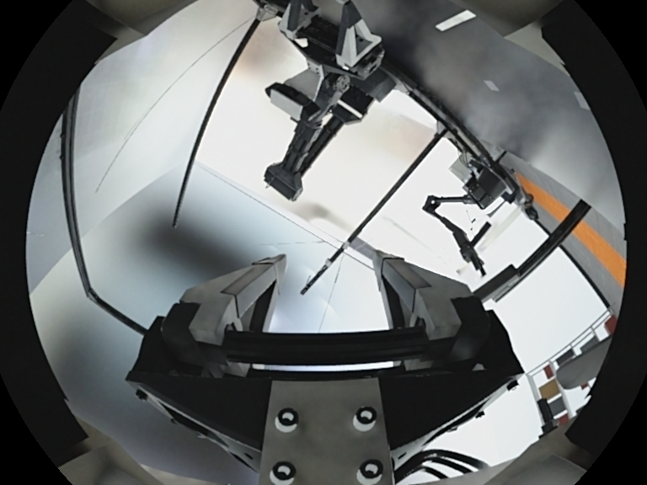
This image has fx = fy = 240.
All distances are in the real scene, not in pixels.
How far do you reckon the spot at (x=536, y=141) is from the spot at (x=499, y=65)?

approximately 159mm

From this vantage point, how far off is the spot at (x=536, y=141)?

approximately 246mm

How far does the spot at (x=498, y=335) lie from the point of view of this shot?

approximately 72mm

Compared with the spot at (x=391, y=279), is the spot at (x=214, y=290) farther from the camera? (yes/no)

no

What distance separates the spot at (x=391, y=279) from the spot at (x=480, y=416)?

approximately 85mm

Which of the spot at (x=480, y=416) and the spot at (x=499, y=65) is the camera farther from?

the spot at (x=499, y=65)

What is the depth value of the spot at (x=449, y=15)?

approximately 147mm

